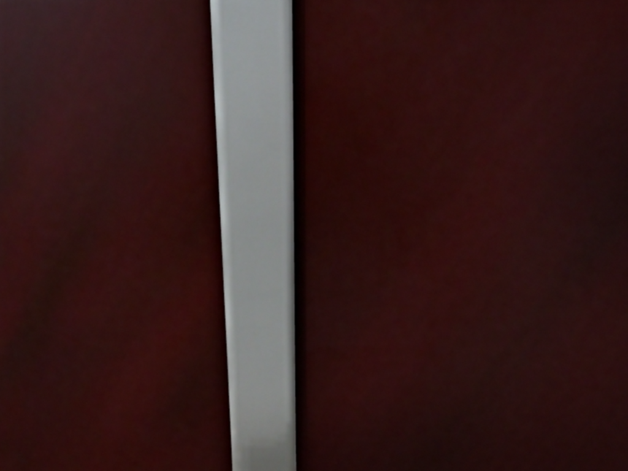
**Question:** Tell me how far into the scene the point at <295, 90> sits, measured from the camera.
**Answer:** around 11.1 centimeters

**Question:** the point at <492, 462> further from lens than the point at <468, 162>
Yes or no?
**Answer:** yes

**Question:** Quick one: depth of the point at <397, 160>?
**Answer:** around 11.5 centimeters

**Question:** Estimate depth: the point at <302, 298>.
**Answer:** around 12.3 centimeters

